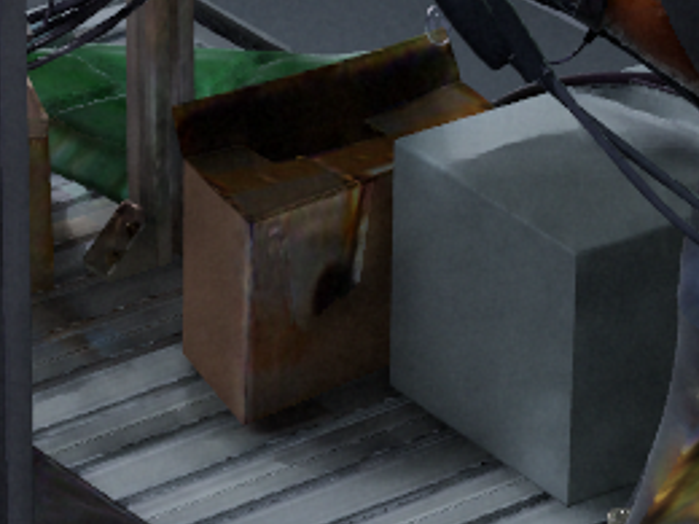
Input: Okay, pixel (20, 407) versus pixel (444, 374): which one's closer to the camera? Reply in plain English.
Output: Pixel (20, 407).
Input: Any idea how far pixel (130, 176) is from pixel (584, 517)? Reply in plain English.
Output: Approximately 0.41 metres.
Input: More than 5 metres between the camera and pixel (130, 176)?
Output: No
